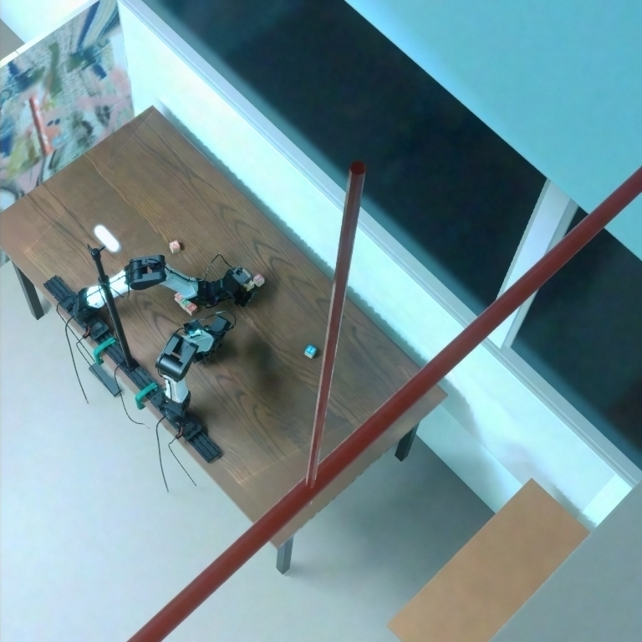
Roughly how far is the point at 529,6 from the point at 334,128 in the actual scene?
=> Roughly 4.2 feet in a straight line.
At what distance from the camera does the point at 449,207 appear?
=> The point at 449,207 sits about 11.9 feet away.
How far back from the lens is the point at 529,6?
=> That's 8.8 feet.
Give me the depth of the point at 334,128.
=> Somewhere near 12.8 feet.
Which of the point at 133,113 or the point at 509,552 is the shorter distance from the camera?
=> the point at 509,552
So is the point at 32,115 further from the camera than 8.6 feet, would you say? (yes/no)
=> Yes.
